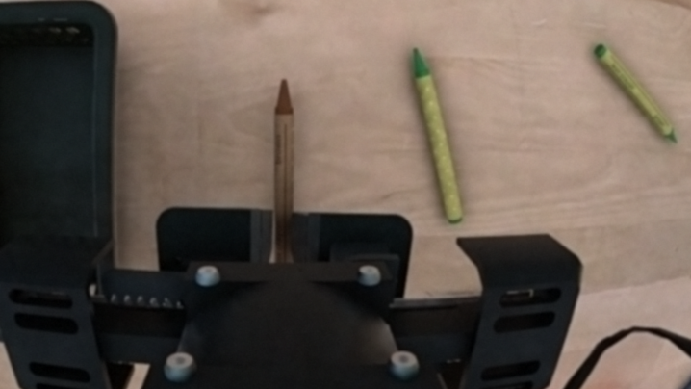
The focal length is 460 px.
<question>Teleop here — fingers closer to the black basket near x=22, y=135 or the green crayon near x=620, y=70?</question>
<answer>the black basket</answer>
<question>you're the gripper. is the yellow-green crayon near x=426, y=81 less than 200 mm from your fingertips? Reply YES or NO.</question>
<answer>YES</answer>
